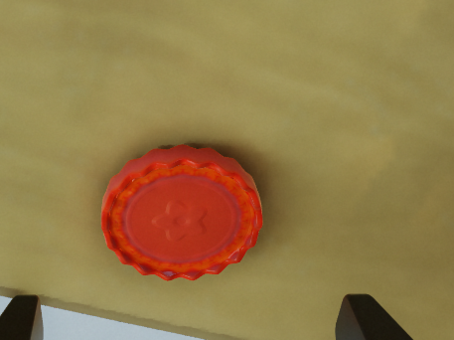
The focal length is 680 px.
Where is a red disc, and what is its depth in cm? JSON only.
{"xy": [166, 238], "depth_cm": 13.9}
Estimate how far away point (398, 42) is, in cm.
11.7
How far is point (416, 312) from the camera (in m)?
0.160
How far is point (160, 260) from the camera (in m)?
0.143
